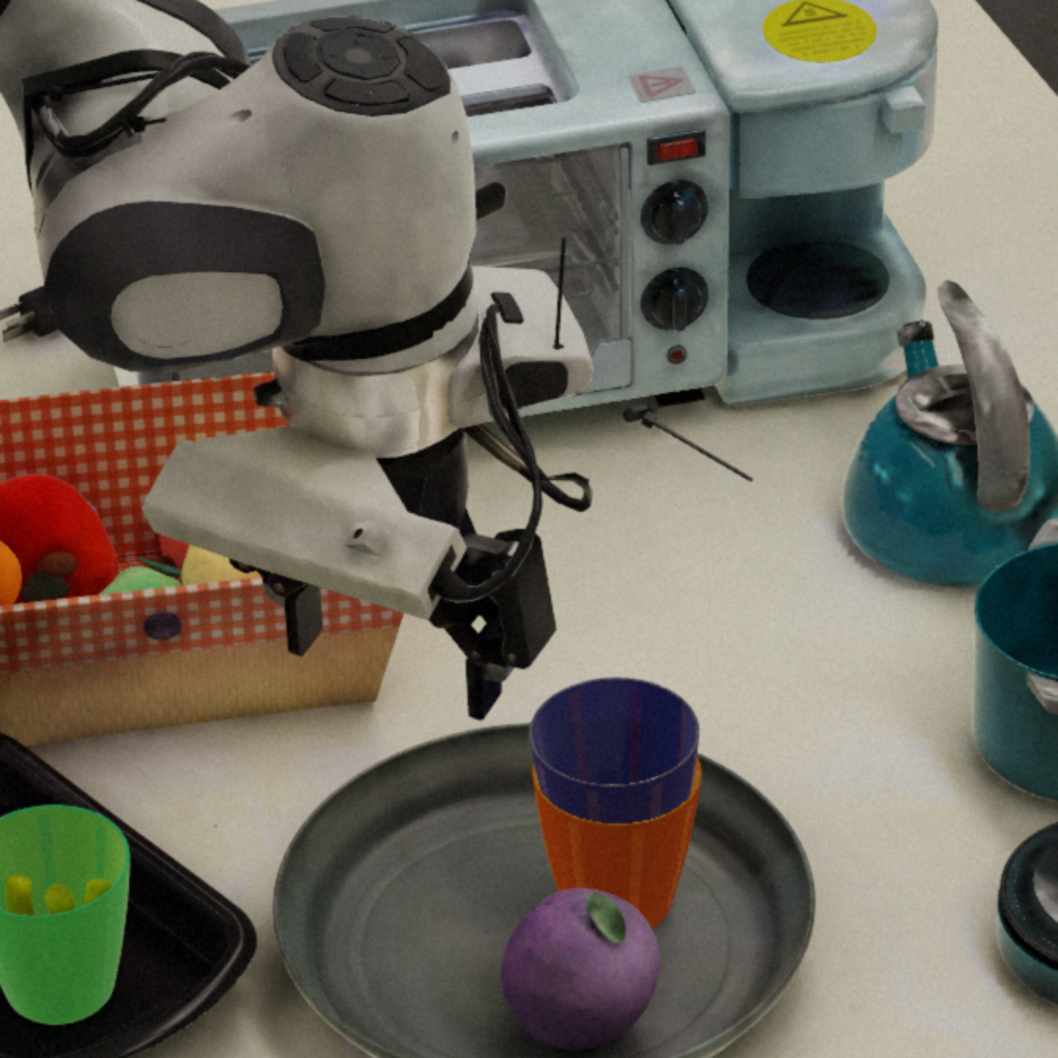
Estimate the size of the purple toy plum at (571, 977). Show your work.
Physical size ≈ 7.6 cm
Endpoints: (522, 1027), (639, 910)
Size in pixels = √((639 - 522)² + (1027 - 910)²) = 165 px
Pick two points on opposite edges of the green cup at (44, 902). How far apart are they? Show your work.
Physical size ≈ 10.0 cm
Endpoints: (44, 806), (44, 1022)
Size in pixels = 1022 - 806 = 216 px
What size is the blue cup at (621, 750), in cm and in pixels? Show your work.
Physical size ≈ 7.9 cm
Endpoints: (532, 750), (697, 750)
Size in pixels = 697 - 532 = 165 px
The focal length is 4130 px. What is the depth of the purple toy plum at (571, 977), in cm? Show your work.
Distance = focal length × physical size / size in pixels = 4130 × 7.6 / 165 = 190.2 cm
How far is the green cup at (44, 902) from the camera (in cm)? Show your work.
Distance = focal length × physical size / size in pixels = 4130 × 10.0 / 216 = 191.2 cm
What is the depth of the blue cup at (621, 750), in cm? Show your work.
Distance = focal length × physical size / size in pixels = 4130 × 7.9 / 165 = 197.7 cm
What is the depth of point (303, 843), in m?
1.963
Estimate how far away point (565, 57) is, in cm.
219.8
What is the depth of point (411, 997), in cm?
191.1
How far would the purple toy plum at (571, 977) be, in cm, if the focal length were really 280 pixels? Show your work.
Distance = focal length × physical size / size in pixels = 280 × 7.6 / 165 = 12.9 cm
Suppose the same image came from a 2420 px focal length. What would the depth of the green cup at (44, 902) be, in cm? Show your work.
Distance = focal length × physical size / size in pixels = 2420 × 10.0 / 216 = 112.0 cm
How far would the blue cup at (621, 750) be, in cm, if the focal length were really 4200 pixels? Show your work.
Distance = focal length × physical size / size in pixels = 4200 × 7.9 / 165 = 201.1 cm
